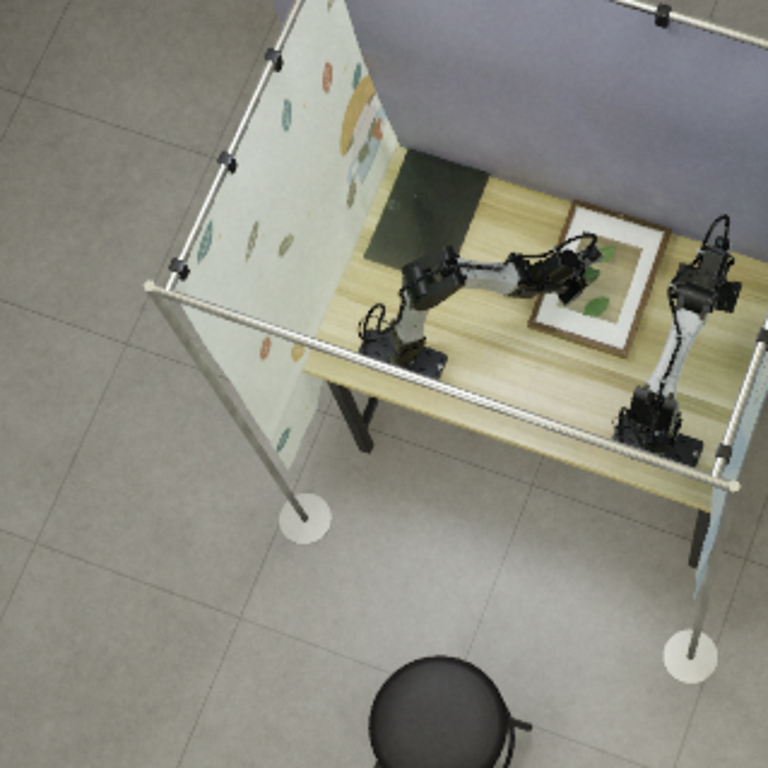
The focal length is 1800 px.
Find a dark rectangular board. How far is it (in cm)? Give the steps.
Position in the image: (439, 193)
Edges: (388, 201), (466, 231)
Size in pixels = √((466 - 388)² + (231 - 201)²) = 84 px
Physical size ≈ 20.3 cm
Depth = focal length · physical size / size in pixels = 1800 · 20.3 / 84 = 435.0 cm
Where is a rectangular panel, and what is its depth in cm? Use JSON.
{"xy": [610, 278], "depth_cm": 415.7}
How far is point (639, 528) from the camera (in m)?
4.762
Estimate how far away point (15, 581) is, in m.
4.792
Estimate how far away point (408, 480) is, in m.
4.827
